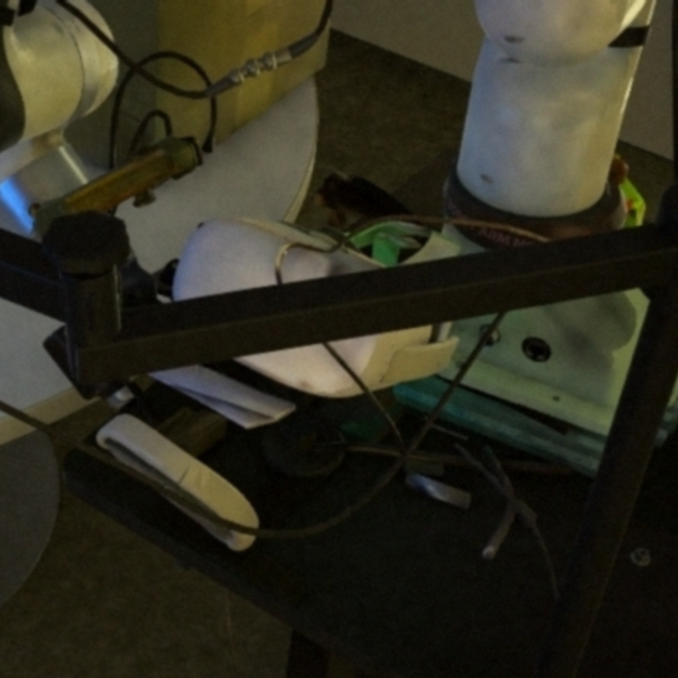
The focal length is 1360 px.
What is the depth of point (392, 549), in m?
0.999
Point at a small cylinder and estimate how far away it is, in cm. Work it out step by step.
Position in the image: (439, 488)
Edge pixels: (406, 478), (470, 502)
Size in pixels = √((470 - 406)² + (502 - 478)²) = 68 px
True size ≈ 5.0 cm
Depth = focal length × true size / size in pixels = 1360 × 5.0 / 68 = 100.0 cm
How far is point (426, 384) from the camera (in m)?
1.075
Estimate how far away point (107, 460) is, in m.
0.767
